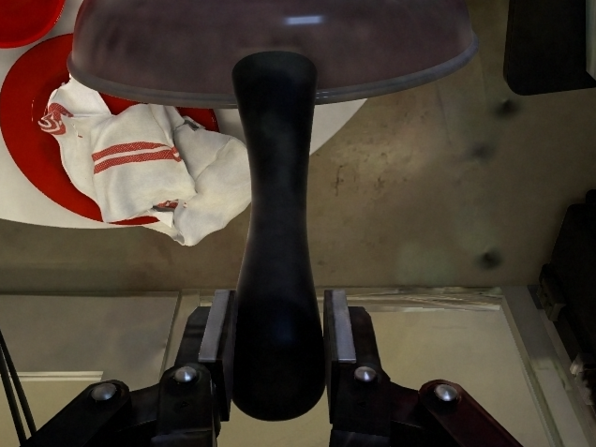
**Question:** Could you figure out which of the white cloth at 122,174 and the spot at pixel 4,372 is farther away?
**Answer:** white cloth at 122,174

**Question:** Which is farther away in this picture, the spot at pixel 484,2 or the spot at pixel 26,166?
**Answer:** spot at pixel 484,2

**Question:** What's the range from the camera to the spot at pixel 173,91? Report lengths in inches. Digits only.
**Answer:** 12.8

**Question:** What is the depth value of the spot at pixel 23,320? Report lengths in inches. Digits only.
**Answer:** 71.0

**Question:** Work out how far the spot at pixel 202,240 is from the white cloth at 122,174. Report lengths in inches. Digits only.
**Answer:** 43.6

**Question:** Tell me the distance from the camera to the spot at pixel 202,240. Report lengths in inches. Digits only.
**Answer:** 69.8

